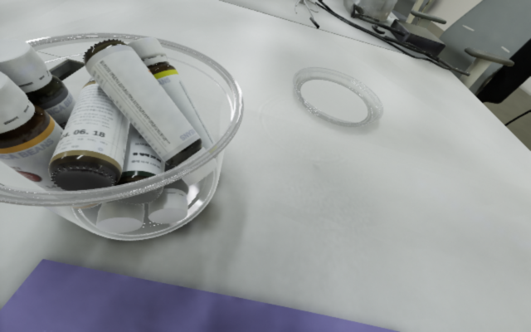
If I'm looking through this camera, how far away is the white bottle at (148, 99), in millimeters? The camera sees the white bottle at (148, 99) at a depth of 99 millimeters.
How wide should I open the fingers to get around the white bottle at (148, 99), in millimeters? Width-wise, the white bottle at (148, 99) comes in at 23 millimeters.
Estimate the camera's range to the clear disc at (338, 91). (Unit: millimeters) The distance between the lens and the clear disc at (338, 91) is 285 millimeters.
